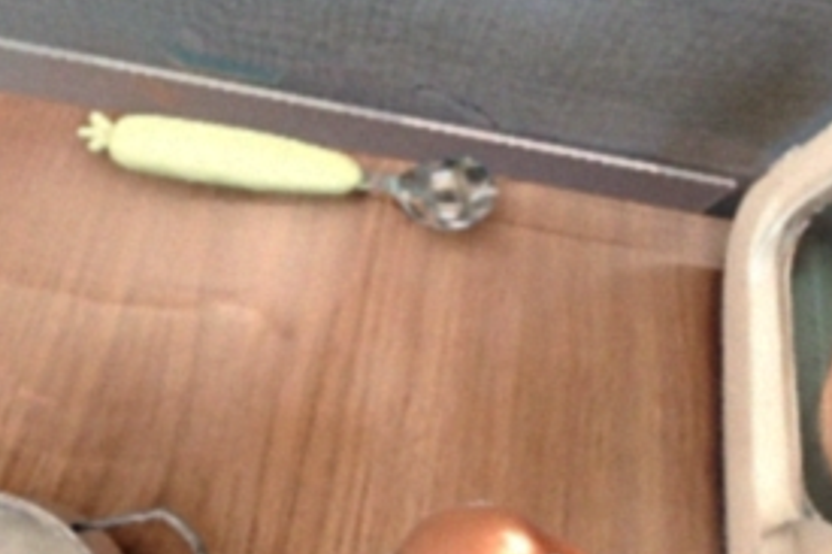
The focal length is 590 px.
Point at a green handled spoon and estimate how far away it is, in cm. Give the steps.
Pixel: (158, 143)
Endpoints: (88, 143), (495, 199)
Apparent span = sqrt((495 - 88)^2 + (199 - 143)^2) = 411 px
Actual span ≈ 14.5 cm
Depth = focal length * actual span / apparent span = 590 * 14.5 / 411 = 20.8 cm
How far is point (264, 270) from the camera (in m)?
0.21
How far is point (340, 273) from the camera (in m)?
0.21
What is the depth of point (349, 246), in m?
0.22
